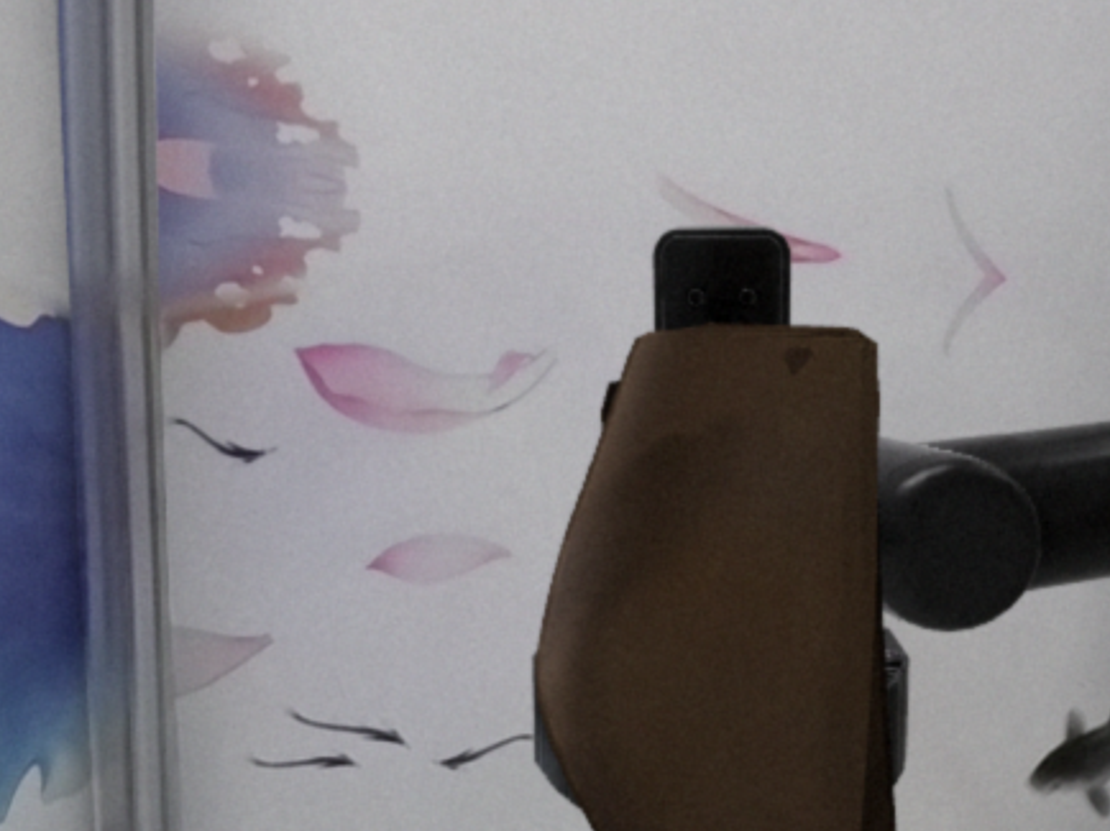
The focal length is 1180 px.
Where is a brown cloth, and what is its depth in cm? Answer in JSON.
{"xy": [712, 433], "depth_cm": 16.4}
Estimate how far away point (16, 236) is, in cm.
67.7
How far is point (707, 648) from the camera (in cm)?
14.6
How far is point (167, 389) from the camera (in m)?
0.777
